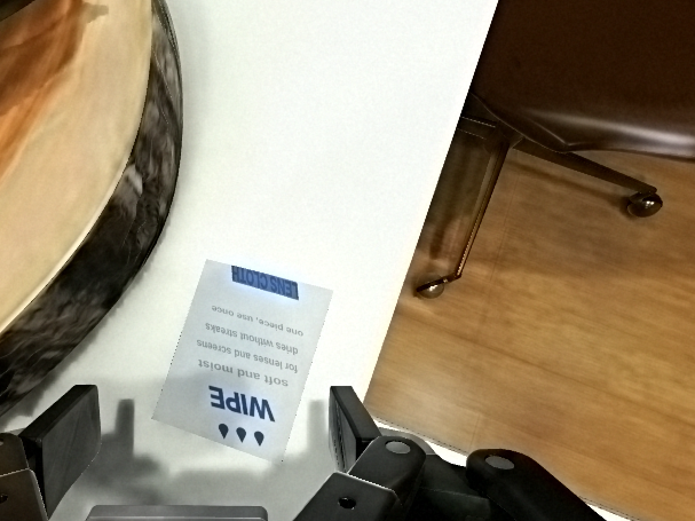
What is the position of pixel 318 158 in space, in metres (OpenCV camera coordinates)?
(-0.022, -0.048, 0.216)

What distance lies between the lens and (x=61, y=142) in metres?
0.128

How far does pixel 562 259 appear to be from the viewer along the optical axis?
3.625ft

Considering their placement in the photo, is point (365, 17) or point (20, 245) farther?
point (365, 17)

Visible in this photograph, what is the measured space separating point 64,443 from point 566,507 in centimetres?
11.0

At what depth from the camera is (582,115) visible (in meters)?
0.564

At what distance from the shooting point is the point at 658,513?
1003 millimetres

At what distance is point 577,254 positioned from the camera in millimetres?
1115

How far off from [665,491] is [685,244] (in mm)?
534

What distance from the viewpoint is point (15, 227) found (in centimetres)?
11.7

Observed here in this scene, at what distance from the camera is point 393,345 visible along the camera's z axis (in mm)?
968

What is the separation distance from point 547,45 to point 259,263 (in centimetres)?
57.3

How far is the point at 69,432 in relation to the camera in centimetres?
9.8

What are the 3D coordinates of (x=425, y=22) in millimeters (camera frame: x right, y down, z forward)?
(30, -123, 250)

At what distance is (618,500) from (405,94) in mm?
1062

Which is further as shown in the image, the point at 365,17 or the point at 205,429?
the point at 365,17

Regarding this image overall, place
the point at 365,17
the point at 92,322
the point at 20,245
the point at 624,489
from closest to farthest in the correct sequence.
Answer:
the point at 20,245 → the point at 92,322 → the point at 365,17 → the point at 624,489
